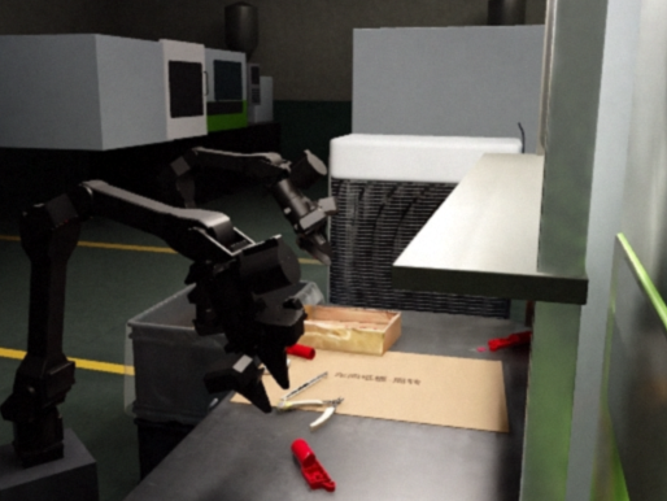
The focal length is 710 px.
> What is the depth value of point (345, 142)?
about 2.27 m
> Measure the straight-line distance from point (29, 412) to the cutting pliers at (280, 408).
about 0.42 m
> Could you check which is nearer to the camera, point (332, 417) or point (505, 496)?
point (505, 496)
